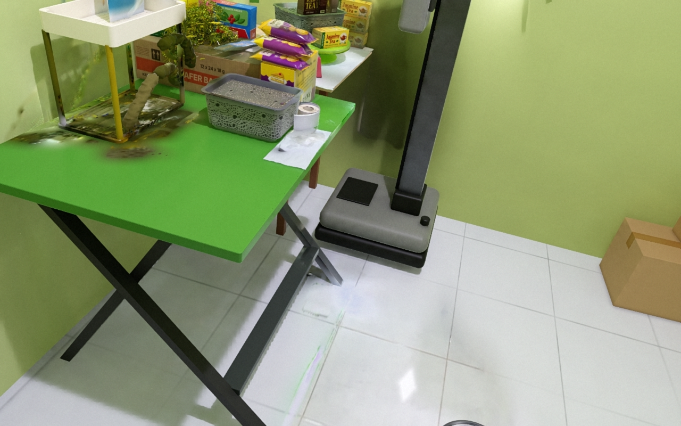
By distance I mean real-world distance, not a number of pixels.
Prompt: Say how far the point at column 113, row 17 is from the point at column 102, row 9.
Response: Roughly 9cm.

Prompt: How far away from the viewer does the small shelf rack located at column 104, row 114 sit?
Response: Roughly 136cm.

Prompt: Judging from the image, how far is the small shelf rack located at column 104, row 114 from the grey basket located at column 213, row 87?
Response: Roughly 31cm.

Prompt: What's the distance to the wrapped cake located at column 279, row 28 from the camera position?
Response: Roughly 141cm.

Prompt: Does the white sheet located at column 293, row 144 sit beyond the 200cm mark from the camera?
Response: Nope.

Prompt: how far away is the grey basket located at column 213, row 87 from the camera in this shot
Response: Roughly 138cm.

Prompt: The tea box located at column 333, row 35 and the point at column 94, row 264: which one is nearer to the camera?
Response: The point at column 94, row 264.

